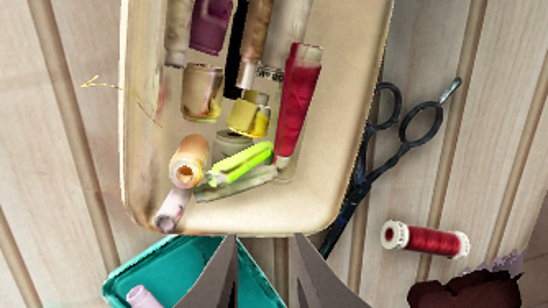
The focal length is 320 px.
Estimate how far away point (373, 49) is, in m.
0.124
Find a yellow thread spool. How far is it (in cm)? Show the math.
Position in the image: (256, 125)
Edges: (244, 134), (258, 92)
Apparent size = sqrt((258 - 244)^2 + (134 - 92)^2) = 44 px
Real size ≈ 2.2 cm
Distance = focal length * real size / apparent size = 320 * 2.2 / 44 = 16.0 cm
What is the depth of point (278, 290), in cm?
24.0
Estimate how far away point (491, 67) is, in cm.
19.3
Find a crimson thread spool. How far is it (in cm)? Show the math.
Position in the image: (297, 105)
Edges: (286, 168), (306, 44)
Apparent size = sqrt((306 - 286)^2 + (168 - 44)^2) = 126 px
Real size ≈ 6.0 cm
Distance = focal length * real size / apparent size = 320 * 6.0 / 126 = 15.2 cm
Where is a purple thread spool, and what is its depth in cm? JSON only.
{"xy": [204, 35], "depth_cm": 14.7}
